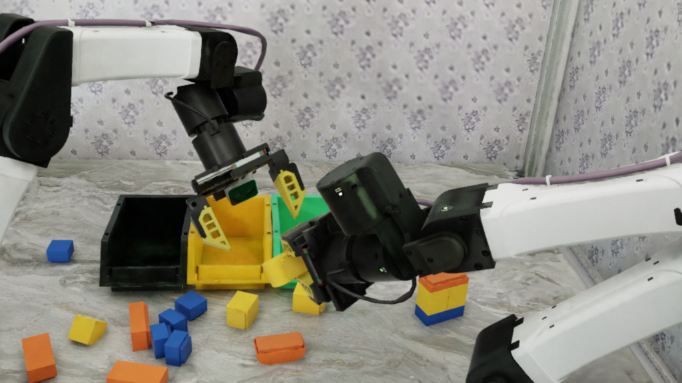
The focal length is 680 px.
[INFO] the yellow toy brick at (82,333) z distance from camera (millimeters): 885
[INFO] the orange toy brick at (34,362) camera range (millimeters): 823
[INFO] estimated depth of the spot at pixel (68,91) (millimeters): 646
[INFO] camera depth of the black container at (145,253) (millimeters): 1082
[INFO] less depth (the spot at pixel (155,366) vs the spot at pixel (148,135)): spot at pixel (155,366)
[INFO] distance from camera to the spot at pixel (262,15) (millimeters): 1285
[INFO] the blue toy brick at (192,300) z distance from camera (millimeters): 946
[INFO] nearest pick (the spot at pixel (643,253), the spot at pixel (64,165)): spot at pixel (643,253)
